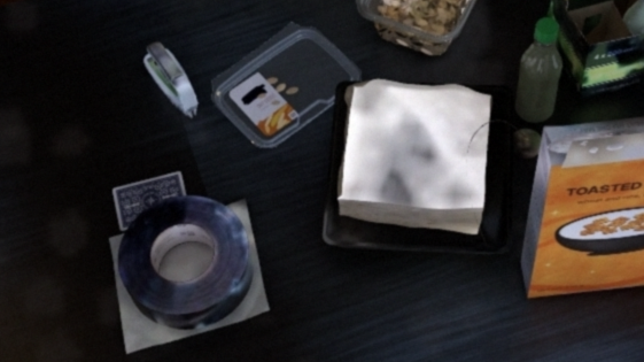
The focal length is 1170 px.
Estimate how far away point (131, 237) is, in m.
1.369
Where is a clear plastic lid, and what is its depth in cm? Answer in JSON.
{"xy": [304, 52], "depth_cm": 152.7}
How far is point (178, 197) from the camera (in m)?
1.389
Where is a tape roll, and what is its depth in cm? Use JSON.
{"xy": [136, 269], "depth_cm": 134.9}
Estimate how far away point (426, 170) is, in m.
1.335
